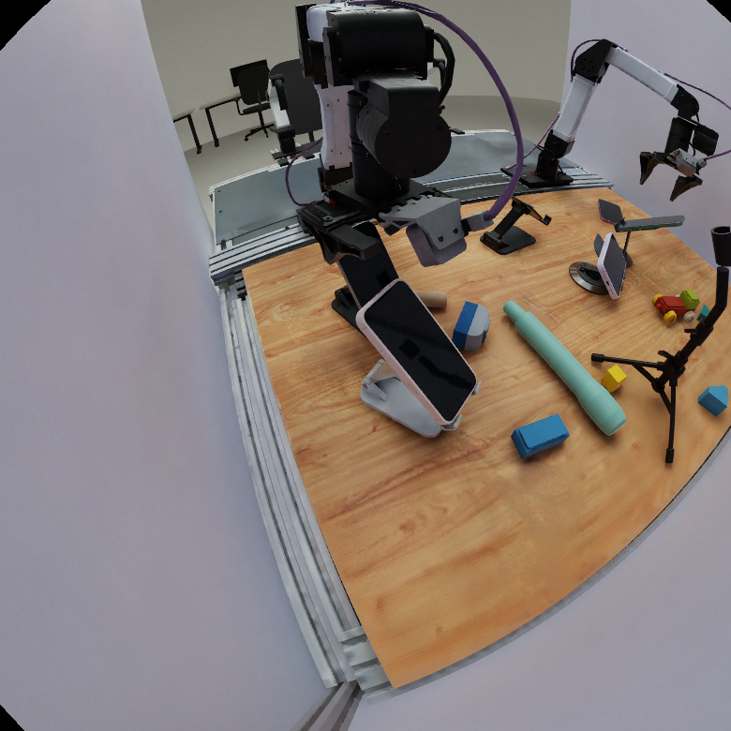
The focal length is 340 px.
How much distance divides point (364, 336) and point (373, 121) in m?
0.324

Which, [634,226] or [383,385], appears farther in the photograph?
[634,226]

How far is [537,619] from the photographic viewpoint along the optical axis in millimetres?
259

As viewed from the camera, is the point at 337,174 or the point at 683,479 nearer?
the point at 683,479

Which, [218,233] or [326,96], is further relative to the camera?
[218,233]

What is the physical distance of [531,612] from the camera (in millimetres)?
256

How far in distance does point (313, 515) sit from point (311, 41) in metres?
0.624

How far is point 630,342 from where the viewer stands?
0.444 metres

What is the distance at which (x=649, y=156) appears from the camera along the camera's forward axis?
491 mm

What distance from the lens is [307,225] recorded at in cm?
35.1

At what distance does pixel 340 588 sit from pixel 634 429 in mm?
421

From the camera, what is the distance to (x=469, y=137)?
1088mm

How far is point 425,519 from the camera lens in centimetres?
33.4

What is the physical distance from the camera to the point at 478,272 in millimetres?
566

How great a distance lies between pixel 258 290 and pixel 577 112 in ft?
2.887

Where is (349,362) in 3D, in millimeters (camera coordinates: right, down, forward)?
(-22, -5, 471)

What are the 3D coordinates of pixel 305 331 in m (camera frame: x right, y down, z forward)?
(-0.092, -0.052, 0.516)
